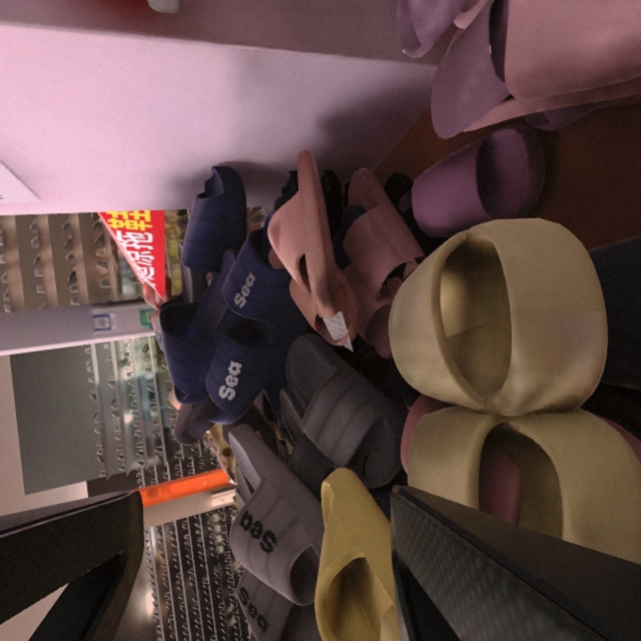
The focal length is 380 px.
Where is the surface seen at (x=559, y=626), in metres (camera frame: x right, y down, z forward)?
(0.014, 0.018, 0.023)

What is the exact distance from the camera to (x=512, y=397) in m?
0.161

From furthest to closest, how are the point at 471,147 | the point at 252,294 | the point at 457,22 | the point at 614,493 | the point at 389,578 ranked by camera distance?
the point at 252,294
the point at 471,147
the point at 457,22
the point at 389,578
the point at 614,493

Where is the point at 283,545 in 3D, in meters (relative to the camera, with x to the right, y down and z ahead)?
(-0.041, 0.253, 0.423)

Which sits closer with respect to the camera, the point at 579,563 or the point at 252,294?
the point at 579,563

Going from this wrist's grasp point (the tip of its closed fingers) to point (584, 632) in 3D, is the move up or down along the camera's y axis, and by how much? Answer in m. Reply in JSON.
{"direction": "up", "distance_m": 0.023}

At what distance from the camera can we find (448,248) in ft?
0.667

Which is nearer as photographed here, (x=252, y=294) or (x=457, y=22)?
(x=457, y=22)

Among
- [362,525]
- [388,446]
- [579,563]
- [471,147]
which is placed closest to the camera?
[579,563]

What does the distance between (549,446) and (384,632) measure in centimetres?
15.5

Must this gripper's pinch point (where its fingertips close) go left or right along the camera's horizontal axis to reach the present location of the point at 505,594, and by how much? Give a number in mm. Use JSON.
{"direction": "right", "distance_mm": 24}

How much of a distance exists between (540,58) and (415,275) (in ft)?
0.465

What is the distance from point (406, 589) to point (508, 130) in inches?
16.42

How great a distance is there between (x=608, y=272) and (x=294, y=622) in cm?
56.7

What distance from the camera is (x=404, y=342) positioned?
0.727 ft

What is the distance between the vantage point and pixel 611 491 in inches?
5.20

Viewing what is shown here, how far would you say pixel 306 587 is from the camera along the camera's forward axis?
476 mm

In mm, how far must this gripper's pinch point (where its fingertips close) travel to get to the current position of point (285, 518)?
417

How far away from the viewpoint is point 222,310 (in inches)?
22.98

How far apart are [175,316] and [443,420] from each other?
0.541 m

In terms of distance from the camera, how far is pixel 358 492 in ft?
1.077

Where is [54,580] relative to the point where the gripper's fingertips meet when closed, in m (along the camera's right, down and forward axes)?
(-0.023, -0.008, -0.027)

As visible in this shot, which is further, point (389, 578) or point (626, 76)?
point (389, 578)

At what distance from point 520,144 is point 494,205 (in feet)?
0.207

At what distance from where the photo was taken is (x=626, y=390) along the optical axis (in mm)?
255

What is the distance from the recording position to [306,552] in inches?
19.35

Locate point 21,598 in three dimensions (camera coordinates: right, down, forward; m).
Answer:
(-0.034, 0.031, 0.042)
